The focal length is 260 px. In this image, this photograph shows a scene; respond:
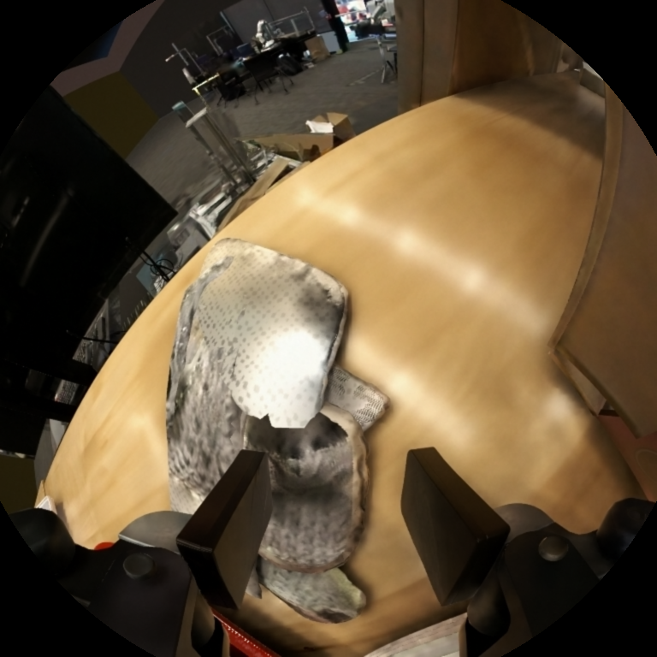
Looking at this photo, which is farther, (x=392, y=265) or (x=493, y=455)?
(x=392, y=265)

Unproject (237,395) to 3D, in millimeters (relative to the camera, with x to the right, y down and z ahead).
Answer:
(-37, 27, 98)

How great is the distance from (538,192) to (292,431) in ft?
0.614

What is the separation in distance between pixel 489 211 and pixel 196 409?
0.591ft

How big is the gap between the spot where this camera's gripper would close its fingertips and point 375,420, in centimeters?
3.4

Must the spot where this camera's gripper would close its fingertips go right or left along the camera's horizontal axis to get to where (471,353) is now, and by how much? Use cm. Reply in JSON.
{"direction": "right", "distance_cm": 5.4}

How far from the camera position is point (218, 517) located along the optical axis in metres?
0.030

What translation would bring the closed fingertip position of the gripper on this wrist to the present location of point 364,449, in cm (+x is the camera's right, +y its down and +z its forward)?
(1.0, 0.3, 2.6)

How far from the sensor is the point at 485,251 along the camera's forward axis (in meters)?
0.103

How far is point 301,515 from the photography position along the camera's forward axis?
7.9cm

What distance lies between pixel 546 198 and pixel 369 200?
11.3cm

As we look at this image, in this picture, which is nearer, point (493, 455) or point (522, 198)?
point (493, 455)

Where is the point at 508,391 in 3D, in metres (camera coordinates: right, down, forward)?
(0.071, 0.025, 0.081)

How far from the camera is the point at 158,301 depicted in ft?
0.537

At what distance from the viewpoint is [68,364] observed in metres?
0.489

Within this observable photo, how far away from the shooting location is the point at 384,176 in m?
0.138

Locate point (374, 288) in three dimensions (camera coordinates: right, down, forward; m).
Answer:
(0.021, -0.018, 0.114)

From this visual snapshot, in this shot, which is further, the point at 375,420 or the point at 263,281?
the point at 263,281

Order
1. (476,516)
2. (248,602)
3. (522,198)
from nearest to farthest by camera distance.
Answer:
(476,516) < (248,602) < (522,198)

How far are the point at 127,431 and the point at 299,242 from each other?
17.7 centimetres

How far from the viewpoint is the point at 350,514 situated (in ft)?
0.253

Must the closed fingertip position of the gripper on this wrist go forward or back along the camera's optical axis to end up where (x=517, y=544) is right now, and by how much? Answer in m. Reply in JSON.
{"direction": "back", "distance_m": 0.041}

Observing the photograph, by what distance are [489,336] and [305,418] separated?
80 millimetres

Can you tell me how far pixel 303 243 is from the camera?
0.446 ft

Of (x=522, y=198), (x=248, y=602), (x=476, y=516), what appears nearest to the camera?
(x=476, y=516)

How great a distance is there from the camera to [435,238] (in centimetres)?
11.3
